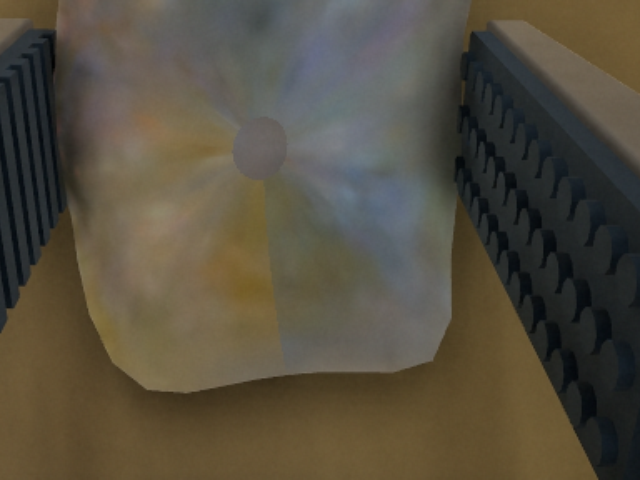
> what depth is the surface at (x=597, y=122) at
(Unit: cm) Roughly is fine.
Around 7 cm
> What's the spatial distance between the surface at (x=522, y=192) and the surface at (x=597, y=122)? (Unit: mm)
Around 12 mm
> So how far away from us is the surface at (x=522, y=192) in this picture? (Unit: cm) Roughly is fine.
Around 8 cm
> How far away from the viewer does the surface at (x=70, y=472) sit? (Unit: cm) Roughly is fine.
Around 12 cm
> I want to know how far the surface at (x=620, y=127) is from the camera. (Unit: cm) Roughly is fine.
Around 6 cm
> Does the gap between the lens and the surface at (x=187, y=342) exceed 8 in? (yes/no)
No
